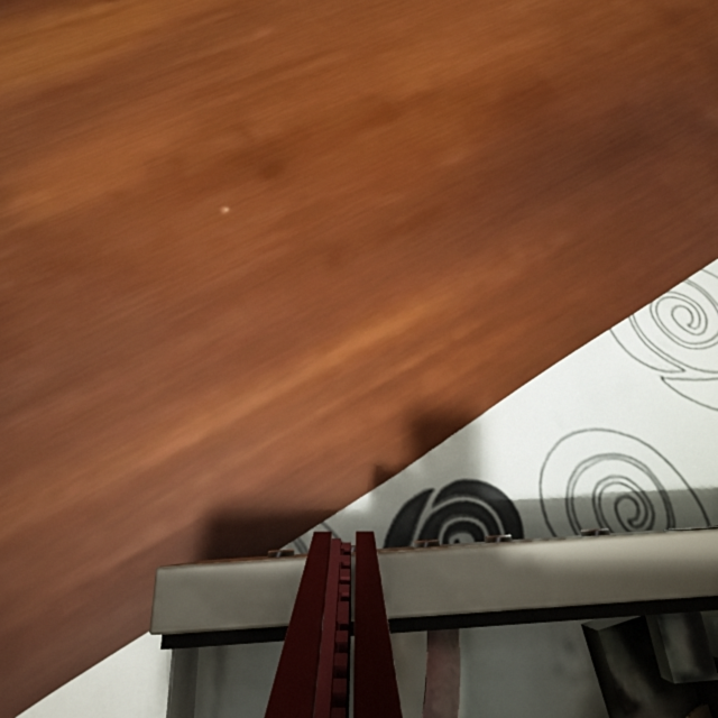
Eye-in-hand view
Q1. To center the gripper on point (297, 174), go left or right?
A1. Left

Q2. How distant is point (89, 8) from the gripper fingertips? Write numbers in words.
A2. Three hundred seventy-five millimetres

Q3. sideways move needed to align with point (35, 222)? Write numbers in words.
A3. Left one hundred fifty-six millimetres

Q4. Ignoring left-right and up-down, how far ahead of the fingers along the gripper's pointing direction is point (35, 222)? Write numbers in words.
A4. One hundred forty-two millimetres

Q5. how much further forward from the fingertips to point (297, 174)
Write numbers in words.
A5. One hundred sixty millimetres

